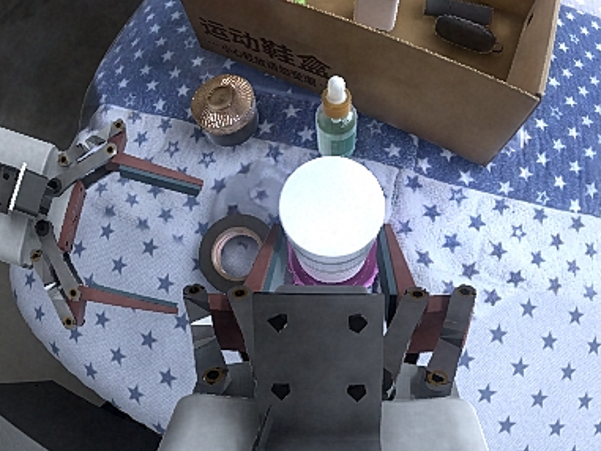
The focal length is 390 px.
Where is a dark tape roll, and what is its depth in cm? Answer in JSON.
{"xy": [227, 227], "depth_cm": 28.1}
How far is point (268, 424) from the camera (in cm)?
7.3
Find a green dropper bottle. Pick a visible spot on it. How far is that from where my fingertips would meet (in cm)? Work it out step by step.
Where the fingertips would meet: pixel (332, 239), depth: about 20.8 cm
Green dropper bottle: pixel (335, 137), depth: about 27.5 cm
Forward = object depth - fingertip depth = 27.5 - 20.8 = 6.7 cm
Right of the fingertips: about 0.1 cm
Down from the fingertips: about -6.2 cm
Distance = sqrt(forward^2 + right^2 + down^2) = sqrt(6.7^2 + 0.1^2 + (-6.2)^2) = 9.1 cm
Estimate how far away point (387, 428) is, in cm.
8.0
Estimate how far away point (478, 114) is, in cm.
25.8
